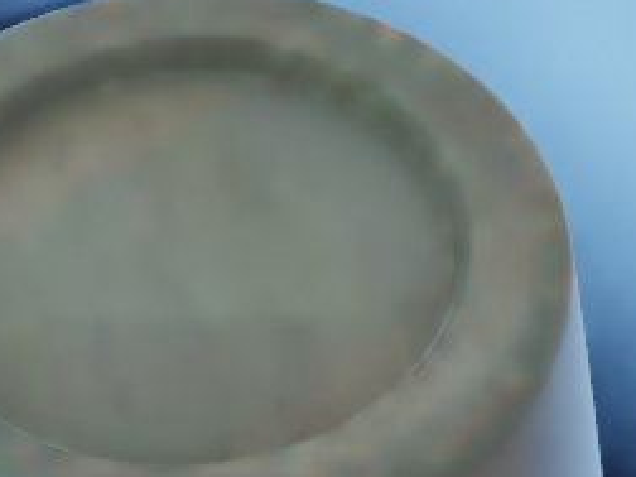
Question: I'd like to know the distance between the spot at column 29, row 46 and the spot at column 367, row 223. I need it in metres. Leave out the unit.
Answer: 0.028

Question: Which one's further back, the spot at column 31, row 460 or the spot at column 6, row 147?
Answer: spot at column 6, row 147

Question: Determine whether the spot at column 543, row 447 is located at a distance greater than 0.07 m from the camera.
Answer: Yes

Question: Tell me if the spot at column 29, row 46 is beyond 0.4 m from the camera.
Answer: No

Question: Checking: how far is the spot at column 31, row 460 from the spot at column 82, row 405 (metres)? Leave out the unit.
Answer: 0.007

